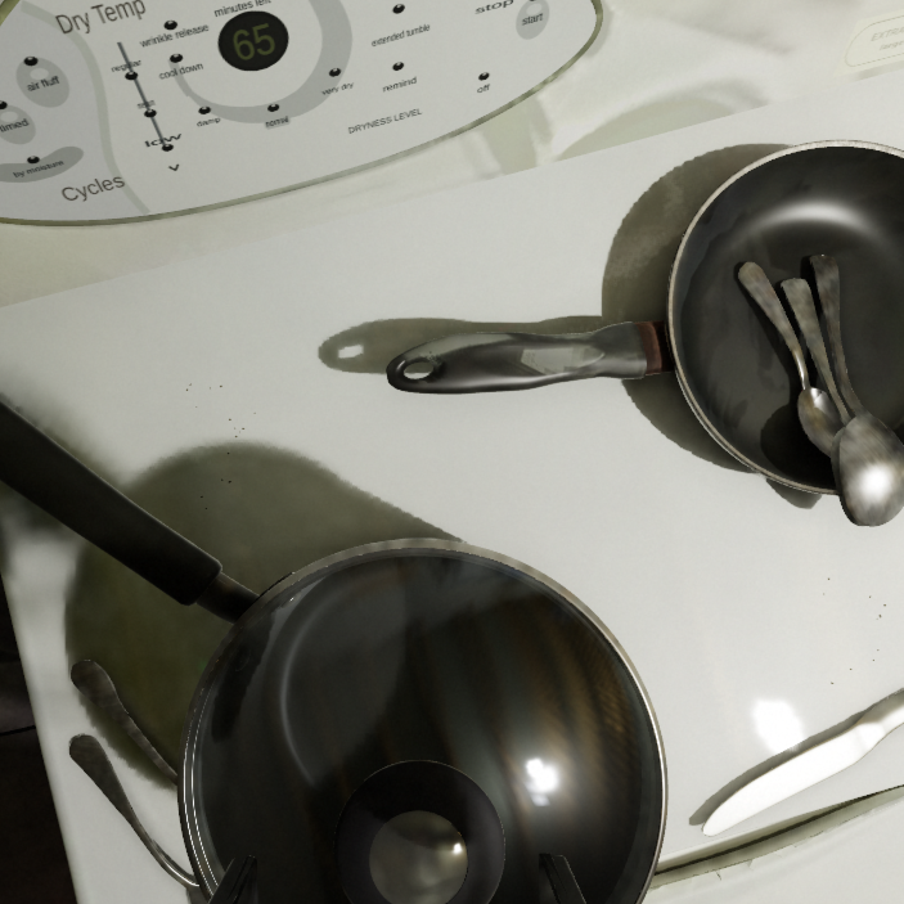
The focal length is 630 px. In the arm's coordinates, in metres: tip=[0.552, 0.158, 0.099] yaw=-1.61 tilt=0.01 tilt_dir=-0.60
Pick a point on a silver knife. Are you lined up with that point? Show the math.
Silver knife: at (805, 777)
Where the gripper would land: (399, 851)
Offset right in the image ≈ 0.234 m
Offset up in the image ≈ -0.048 m (measured in the arm's xy plane; from this camera angle, the point appears above the landing spot)
Image right, in the arm's axes = (cos(yaw), sin(yaw)) = (cos(-1.61), sin(-1.61)) = (-0.039, -0.999)
Image up, in the arm's axes = (-sin(yaw), cos(yaw)) = (0.999, -0.039)
Move = offset right × image right + offset up × image up = 0.234 × (-0.039, -0.999) + (-0.048) × (0.999, -0.039) = (-0.057, -0.232) m
Target = tip + move = (0.552, 0.158) + (-0.057, -0.232) = (0.495, -0.074) m
Distance to move = √((-0.057)² + (-0.232)²) = 0.239 m
Lined up (within 0.02 m)? 0.239 ≥ 0.02, so no
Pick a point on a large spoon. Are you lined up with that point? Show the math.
Large spoon: at (799, 288)
Where the gripper would land: (399, 851)
Offset right in the image ≈ 0.243 m
Offset up in the image ≈ 0.243 m
Image right, in the arm's axes = (cos(yaw), sin(yaw)) = (cos(-1.61), sin(-1.61)) = (-0.039, -0.999)
Image up, in the arm's axes = (-sin(yaw), cos(yaw)) = (0.999, -0.039)
Move = offset right × image right + offset up × image up = 0.243 × (-0.039, -0.999) + 0.243 × (0.999, -0.039) = (0.233, -0.252) m
Target = tip + move = (0.552, 0.158) + (0.233, -0.252) = (0.785, -0.094) m
Distance to move = √(0.233² + (-0.252)²) = 0.343 m
Lined up (within 0.02 m)? 0.343 ≥ 0.02, so no
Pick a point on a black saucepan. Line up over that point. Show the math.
Black saucepan: at (196, 581)
Where the gripper would land: (399, 851)
Offset right in the image ≈ -0.084 m
Offset up in the image ≈ 0.076 m
Image right, in the arm's axes = (cos(yaw), sin(yaw)) = (cos(-1.61), sin(-1.61)) = (-0.039, -0.999)
Image up, in the arm's axes = (-sin(yaw), cos(yaw)) = (0.999, -0.039)
Move = offset right × image right + offset up × image up = -0.084 × (-0.039, -0.999) + 0.076 × (0.999, -0.039) = (0.079, 0.081) m
Target = tip + move = (0.552, 0.158) + (0.079, 0.081) = (0.631, 0.239) m
Distance to move = √(0.079² + 0.081²) = 0.113 m
Lined up to begin with (within 0.02 m)? 0.113 ≥ 0.02, so no
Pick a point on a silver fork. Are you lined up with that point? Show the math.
Silver fork: at (99, 769)
Where the gripper would land: (399, 851)
Offset right in the image ≈ -0.176 m
Offset up in the image ≈ -0.042 m (measured in the arm's xy plane; from this camera angle, the point appears above the landing spot)
Image right, in the arm's axes = (cos(yaw), sin(yaw)) = (cos(-1.61), sin(-1.61)) = (-0.039, -0.999)
Image up, in the arm's axes = (-sin(yaw), cos(yaw)) = (0.999, -0.039)
Move = offset right × image right + offset up × image up = -0.176 × (-0.039, -0.999) + (-0.042) × (0.999, -0.039) = (-0.035, 0.177) m
Target = tip + move = (0.552, 0.158) + (-0.035, 0.177) = (0.517, 0.335) m
Distance to move = √((-0.035)² + 0.177²) = 0.180 m
Lined up (within 0.02 m)? 0.180 ≥ 0.02, so no
